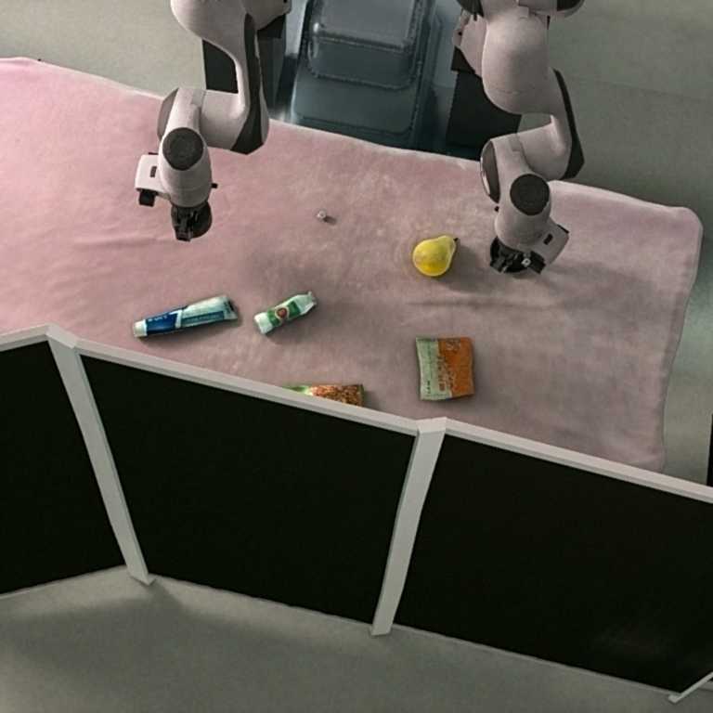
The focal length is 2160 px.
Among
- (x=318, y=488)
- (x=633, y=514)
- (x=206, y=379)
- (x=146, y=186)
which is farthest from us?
(x=146, y=186)

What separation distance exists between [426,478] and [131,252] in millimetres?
1061

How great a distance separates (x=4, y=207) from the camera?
13.190ft

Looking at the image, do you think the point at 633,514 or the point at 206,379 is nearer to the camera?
the point at 206,379

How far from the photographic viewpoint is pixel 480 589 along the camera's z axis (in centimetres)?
388.4

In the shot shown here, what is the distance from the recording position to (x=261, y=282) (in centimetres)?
399.8

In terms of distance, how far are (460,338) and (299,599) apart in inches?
28.41

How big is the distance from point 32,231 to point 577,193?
102.5cm

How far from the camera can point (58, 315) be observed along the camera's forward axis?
396.8cm

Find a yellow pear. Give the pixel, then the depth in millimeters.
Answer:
[438,262], 3957 millimeters

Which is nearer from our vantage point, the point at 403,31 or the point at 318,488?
the point at 318,488

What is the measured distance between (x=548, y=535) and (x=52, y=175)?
127.1 cm

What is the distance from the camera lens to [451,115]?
4.313m

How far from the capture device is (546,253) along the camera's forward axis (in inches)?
149.97

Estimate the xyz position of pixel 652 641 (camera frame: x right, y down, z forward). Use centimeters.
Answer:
(54.3, 52.4, 395.7)

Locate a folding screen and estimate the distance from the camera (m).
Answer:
(148,503), 3.790 m

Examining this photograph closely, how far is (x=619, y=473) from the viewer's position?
287.1 cm

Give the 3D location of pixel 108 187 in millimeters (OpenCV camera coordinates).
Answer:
(-465, -318, 4039)

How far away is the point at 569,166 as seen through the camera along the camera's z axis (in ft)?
12.298
